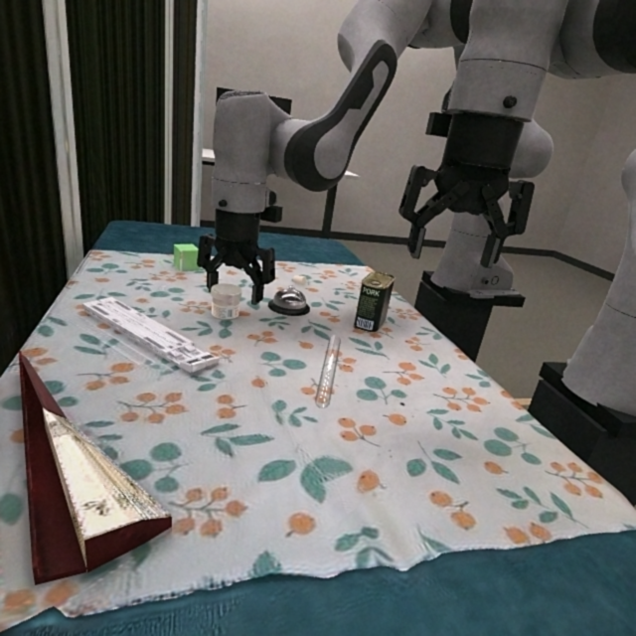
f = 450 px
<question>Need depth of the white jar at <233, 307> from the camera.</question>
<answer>79.4 centimetres.</answer>
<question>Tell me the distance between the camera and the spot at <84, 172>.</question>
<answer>123.3 centimetres.</answer>
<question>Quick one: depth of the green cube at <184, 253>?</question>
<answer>99.1 centimetres.</answer>
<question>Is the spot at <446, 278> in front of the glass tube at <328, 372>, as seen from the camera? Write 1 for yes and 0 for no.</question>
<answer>0</answer>
